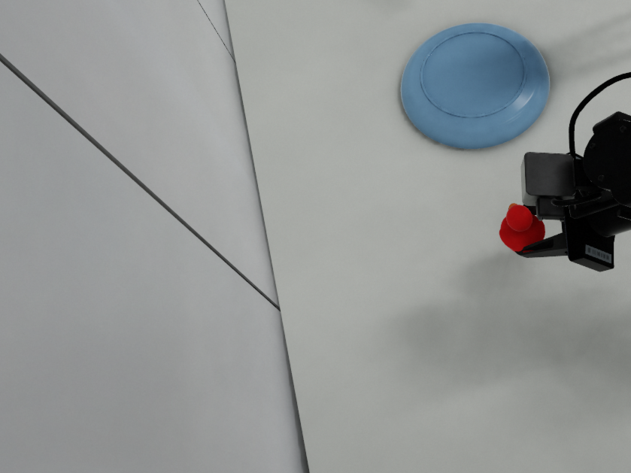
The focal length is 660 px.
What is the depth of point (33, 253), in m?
0.342
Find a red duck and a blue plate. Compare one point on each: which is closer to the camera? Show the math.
Red duck: at (520, 227), depth ≈ 66.9 cm
Blue plate: at (491, 108), depth ≈ 83.0 cm
Compare the depths: 66.9 < 83.0
Closer to the camera: red duck
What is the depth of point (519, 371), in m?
0.704
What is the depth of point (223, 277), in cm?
62.7
